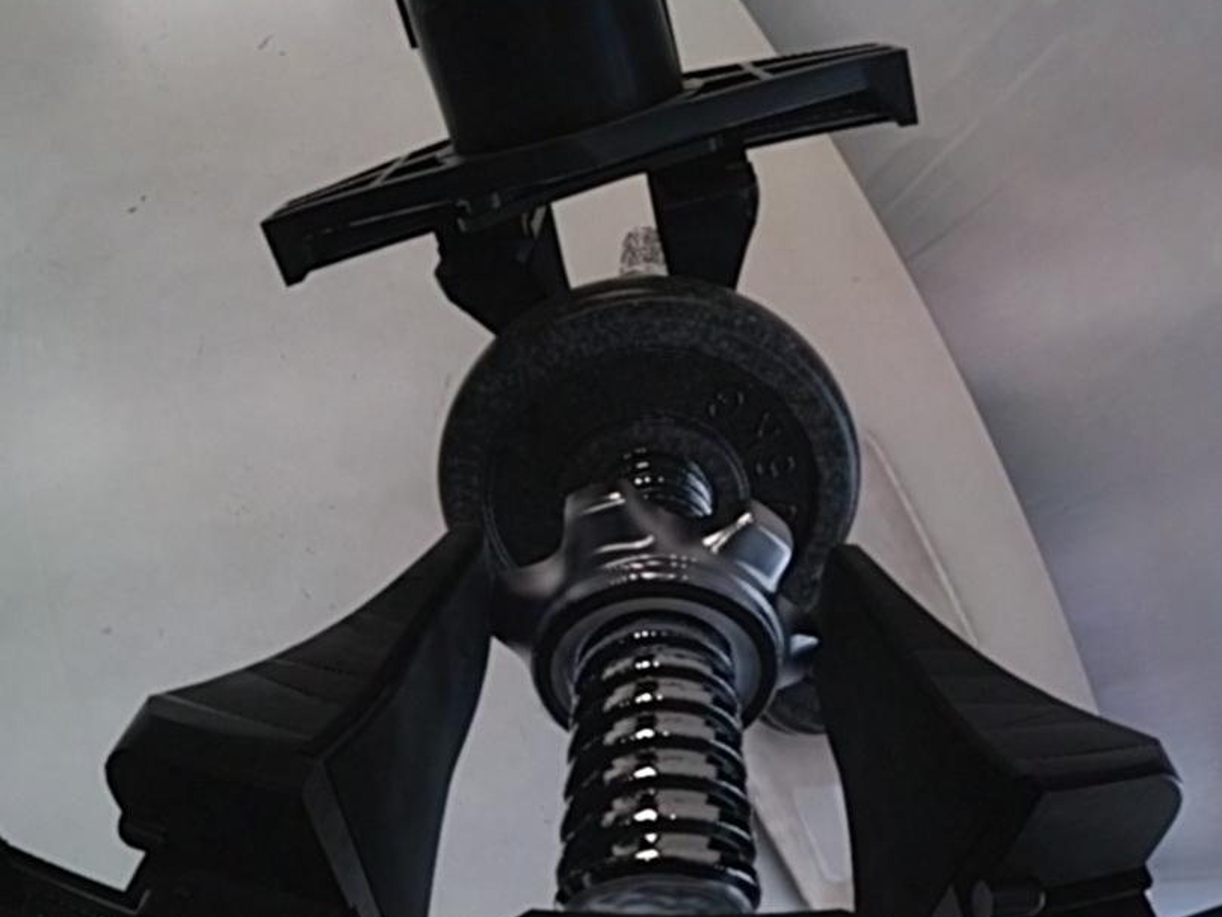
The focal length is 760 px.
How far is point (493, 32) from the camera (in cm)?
13.7
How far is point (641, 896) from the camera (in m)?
0.070
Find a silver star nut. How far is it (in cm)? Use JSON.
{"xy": [743, 567], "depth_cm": 11.0}
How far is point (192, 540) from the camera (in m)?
0.302
